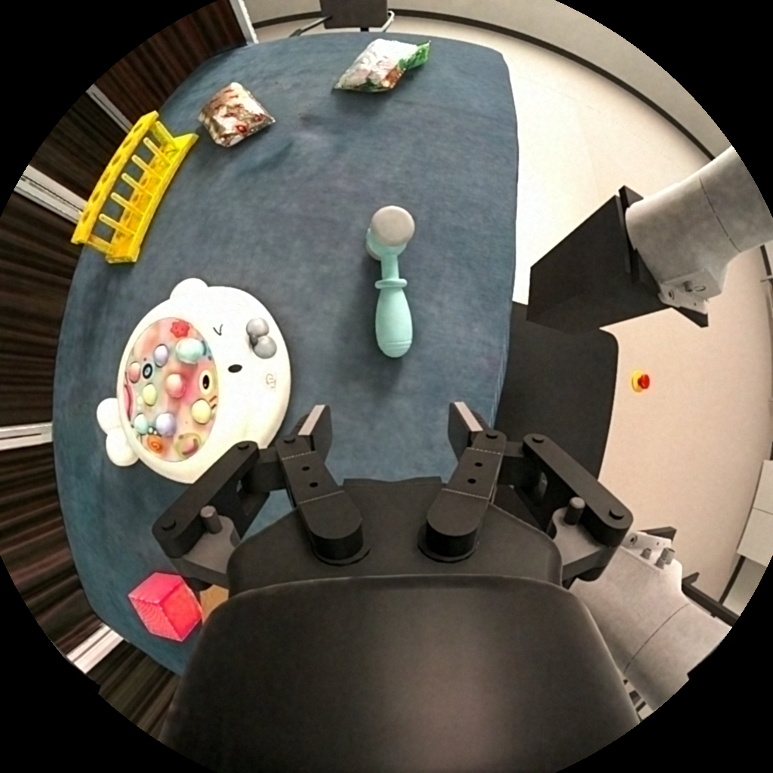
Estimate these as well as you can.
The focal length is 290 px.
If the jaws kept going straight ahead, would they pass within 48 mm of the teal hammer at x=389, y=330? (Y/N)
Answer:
Y.
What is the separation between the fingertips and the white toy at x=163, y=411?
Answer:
~228 mm.
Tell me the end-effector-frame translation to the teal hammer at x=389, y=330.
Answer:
Right by 1 mm, up by 36 mm, forward by 100 mm.
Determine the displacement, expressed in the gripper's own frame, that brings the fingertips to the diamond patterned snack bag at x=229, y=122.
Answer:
Left by 212 mm, up by 331 mm, forward by 192 mm.
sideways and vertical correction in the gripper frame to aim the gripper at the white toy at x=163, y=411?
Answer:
Left by 217 mm, down by 26 mm.
